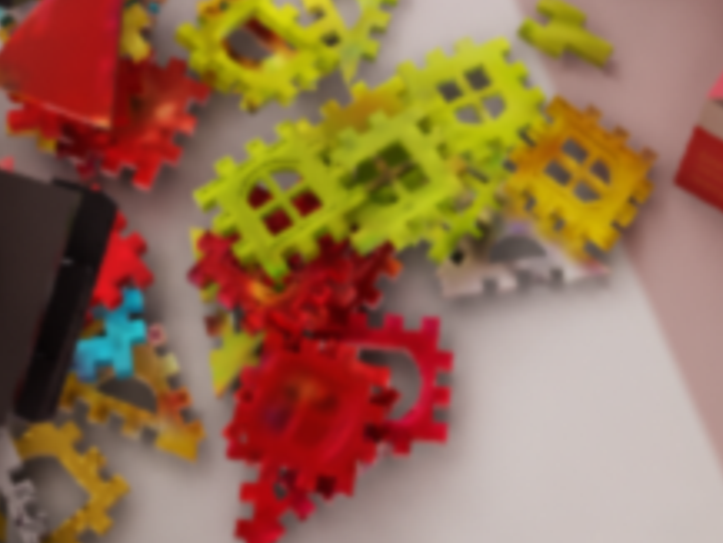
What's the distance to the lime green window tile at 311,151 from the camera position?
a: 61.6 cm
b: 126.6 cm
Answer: a
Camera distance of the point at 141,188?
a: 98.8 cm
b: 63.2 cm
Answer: b
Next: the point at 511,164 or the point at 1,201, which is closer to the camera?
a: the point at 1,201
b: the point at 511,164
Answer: a
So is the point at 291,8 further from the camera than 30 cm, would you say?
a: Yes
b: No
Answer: a
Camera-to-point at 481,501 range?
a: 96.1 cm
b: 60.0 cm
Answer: b
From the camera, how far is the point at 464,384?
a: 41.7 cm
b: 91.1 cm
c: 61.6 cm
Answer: c
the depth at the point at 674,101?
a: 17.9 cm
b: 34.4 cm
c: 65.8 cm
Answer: c
